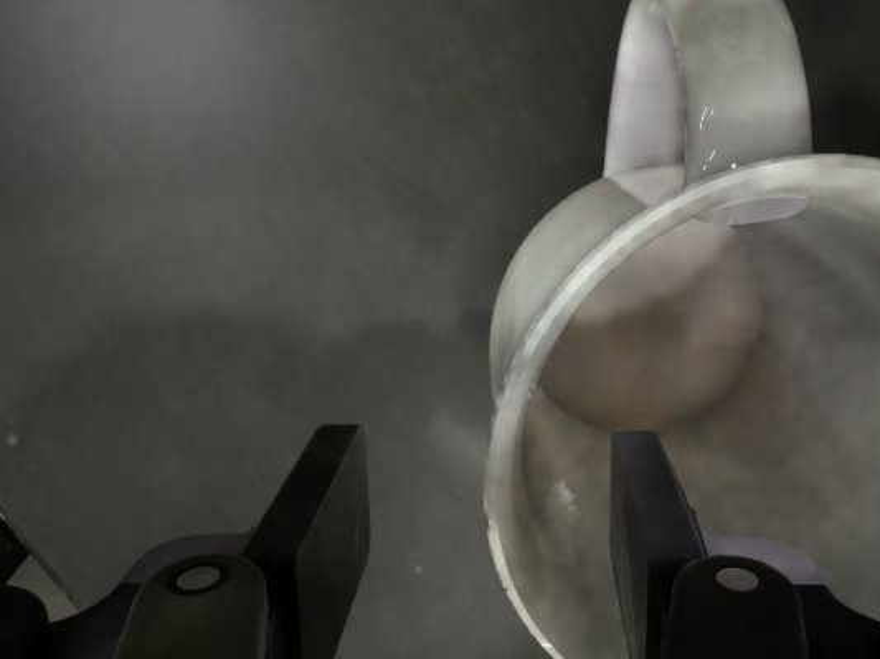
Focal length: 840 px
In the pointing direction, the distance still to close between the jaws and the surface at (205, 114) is 8 cm.
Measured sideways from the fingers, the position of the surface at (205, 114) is 7 cm left.
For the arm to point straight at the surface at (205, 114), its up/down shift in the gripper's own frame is 5 cm up.
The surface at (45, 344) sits 13 cm from the gripper's fingertips.
